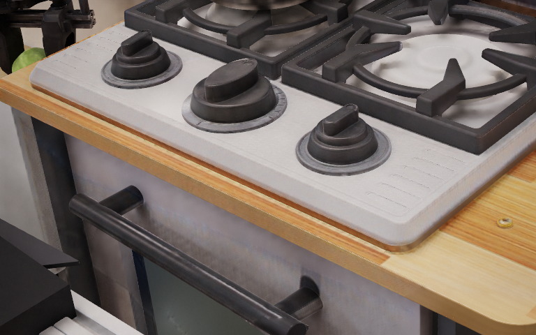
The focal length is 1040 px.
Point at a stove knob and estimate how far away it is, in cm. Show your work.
Position in the image: (236, 82)
Edges: (195, 114), (266, 78)
Apparent size = sqrt((266 - 195)^2 + (114 - 78)^2) = 80 px
Physical size ≈ 4.6 cm
Depth = focal length * physical size / apparent size = 1040 * 4.6 / 80 = 59.8 cm
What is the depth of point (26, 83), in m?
0.65
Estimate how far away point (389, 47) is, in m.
0.59
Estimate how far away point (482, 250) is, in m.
0.48
